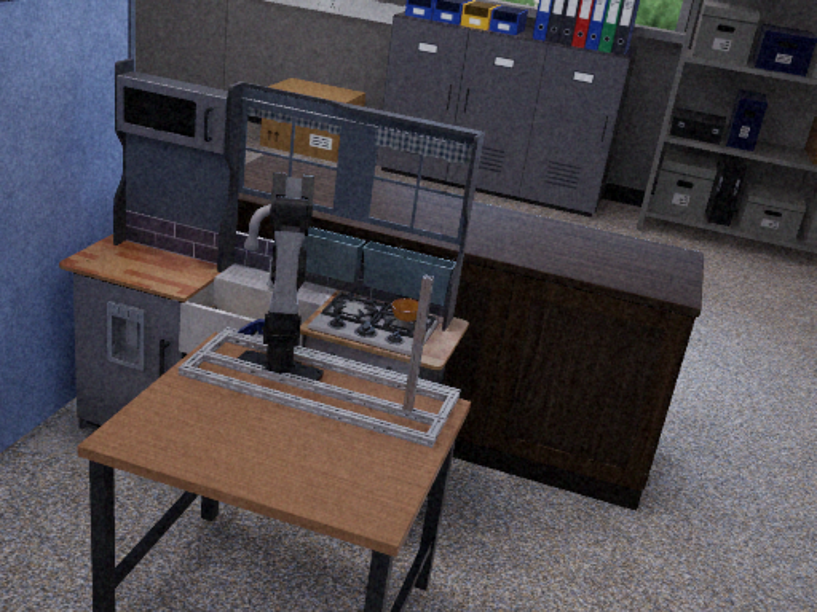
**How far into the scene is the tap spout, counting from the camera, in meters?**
2.36

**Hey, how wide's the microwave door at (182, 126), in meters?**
0.15

